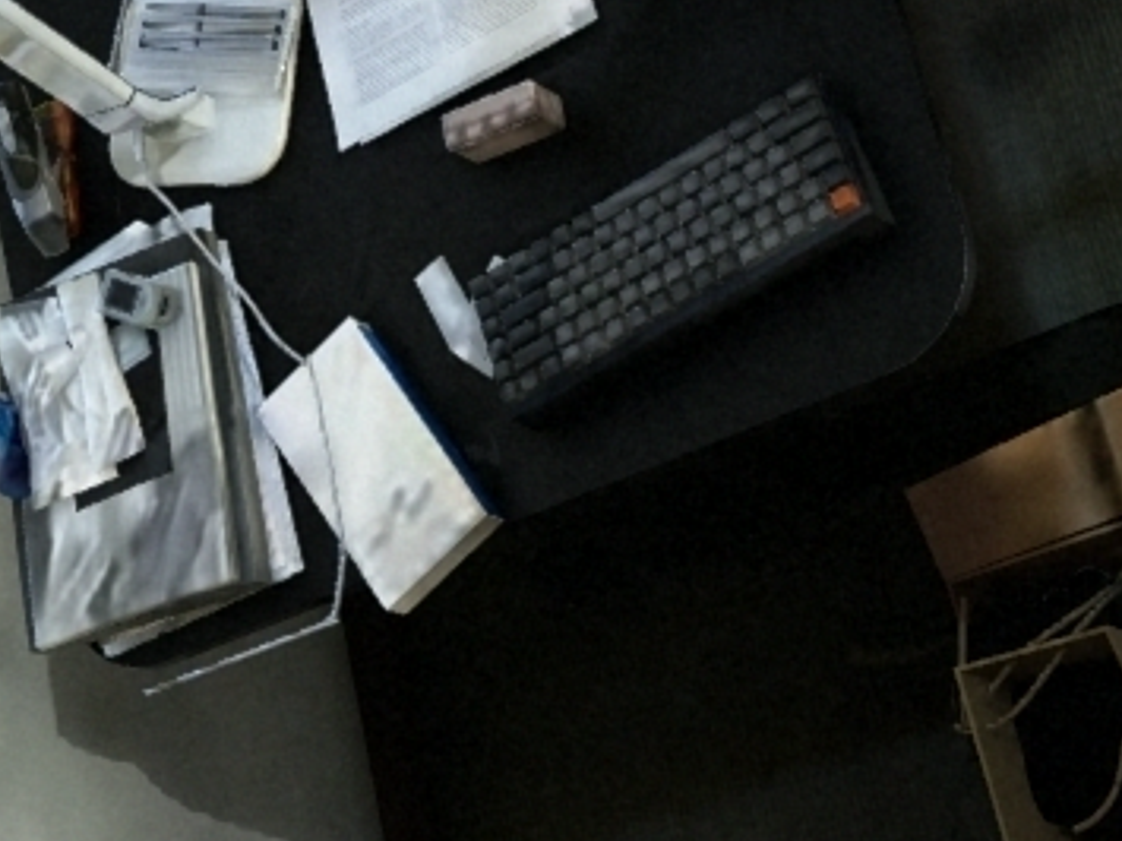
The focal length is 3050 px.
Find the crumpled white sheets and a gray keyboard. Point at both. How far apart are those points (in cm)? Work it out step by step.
Crumpled white sheets: at (17, 333), depth ~ 246.6 cm
Gray keyboard: at (719, 241), depth ~ 212.2 cm
Difference in the image plane ~ 52.2 cm
Depth difference = 246.6 - 212.2 = 34.4 cm
Distance = sqrt(difference in the image plane**2 + depth difference**2) = sqrt(52.2**2 + 34.4**2) = 62.5 cm
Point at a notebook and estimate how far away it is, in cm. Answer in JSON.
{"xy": [251, 529], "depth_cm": 232.3}
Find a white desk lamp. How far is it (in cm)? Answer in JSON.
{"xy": [225, 131], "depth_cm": 243.6}
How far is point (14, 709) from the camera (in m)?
2.570
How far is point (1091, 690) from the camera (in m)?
2.475
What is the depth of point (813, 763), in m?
2.855
